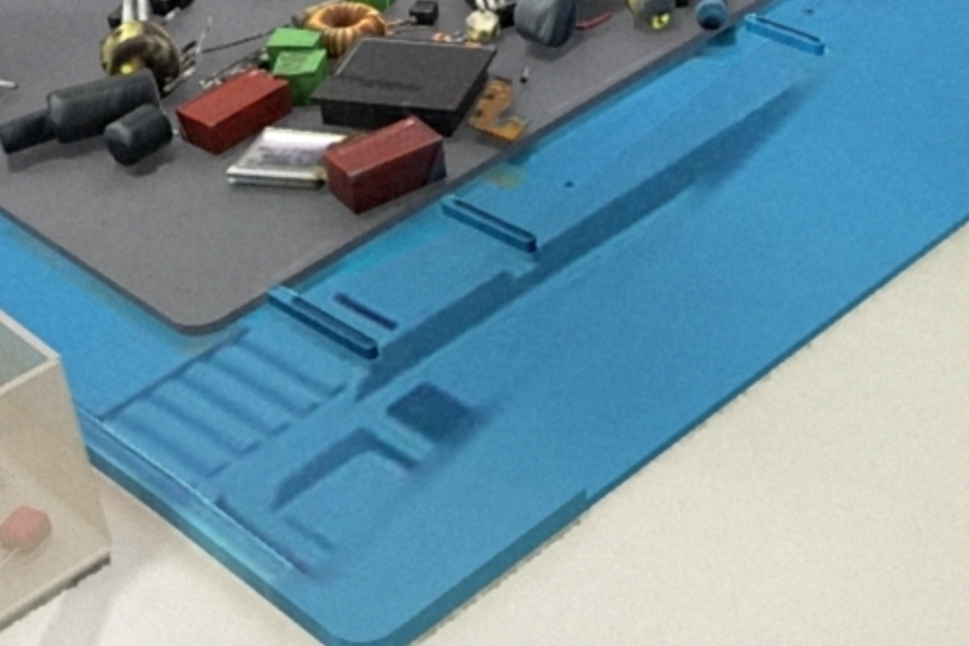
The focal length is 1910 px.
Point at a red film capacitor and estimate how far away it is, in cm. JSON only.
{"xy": [369, 176], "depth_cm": 40.2}
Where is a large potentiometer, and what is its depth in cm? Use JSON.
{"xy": [152, 36], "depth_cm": 44.3}
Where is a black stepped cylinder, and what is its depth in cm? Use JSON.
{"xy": [104, 98], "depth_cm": 43.2}
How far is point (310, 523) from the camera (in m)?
0.33
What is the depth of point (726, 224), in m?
0.40
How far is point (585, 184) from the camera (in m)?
0.42
